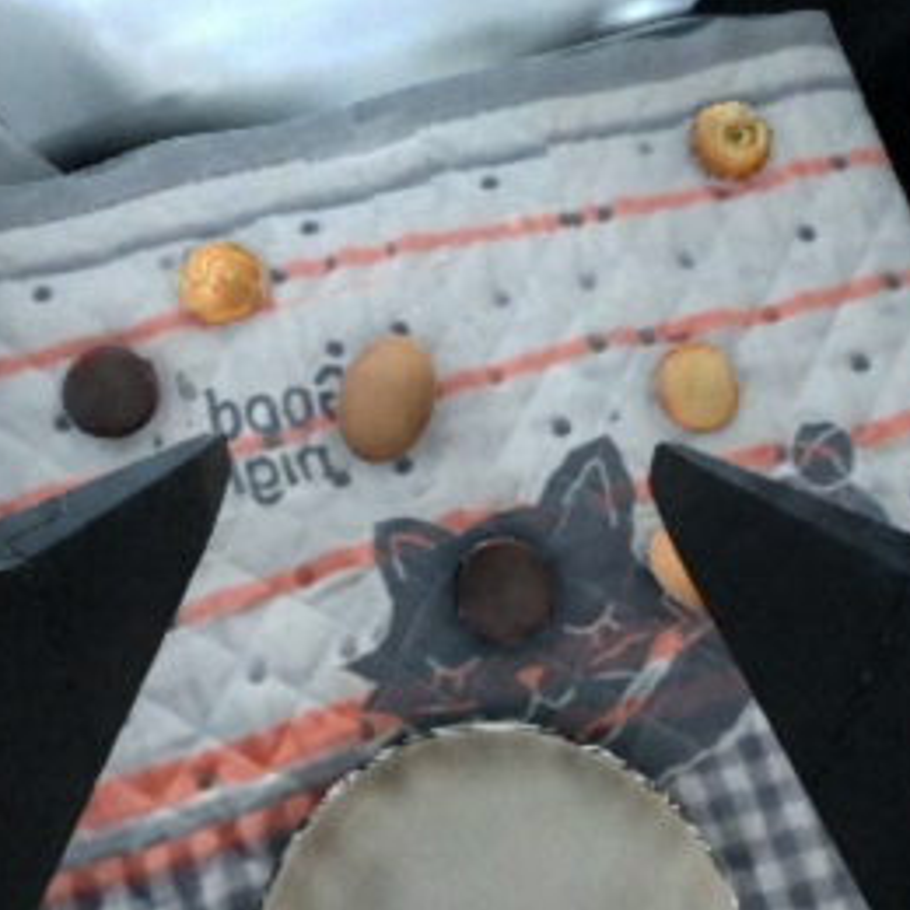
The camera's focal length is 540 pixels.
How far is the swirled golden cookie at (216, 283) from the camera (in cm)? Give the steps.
Actual size ≈ 4.2 cm
Opposite edges: (175, 283), (261, 283)
Apparent size = 261 - 175 = 86 px
Depth = focal length × actual size / apparent size = 540 × 4.2 / 86 = 26.4 cm
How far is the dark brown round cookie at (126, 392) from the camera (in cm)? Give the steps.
Actual size ≈ 4.7 cm
Opposite edges: (63, 392), (161, 392)
Apparent size = 161 - 63 = 98 px
Depth = focal length × actual size / apparent size = 540 × 4.7 / 98 = 25.9 cm
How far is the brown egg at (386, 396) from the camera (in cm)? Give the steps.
Actual size ≈ 5.7 cm
Opposite edges: (365, 461), (407, 336)
Apparent size = √((407 - 365)² + (461 - 336)²) = 132 px
Depth = focal length × actual size / apparent size = 540 × 5.7 / 132 = 23.3 cm
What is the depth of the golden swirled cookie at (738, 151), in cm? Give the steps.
Actual size ≈ 4.3 cm
Opposite edges: (700, 114), (759, 172)
Apparent size = √((759 - 700)² + (172 - 114)²) = 83 px
Depth = focal length × actual size / apparent size = 540 × 4.3 / 83 = 28.0 cm
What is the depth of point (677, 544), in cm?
10.0
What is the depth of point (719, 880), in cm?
20.9
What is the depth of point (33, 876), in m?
0.063
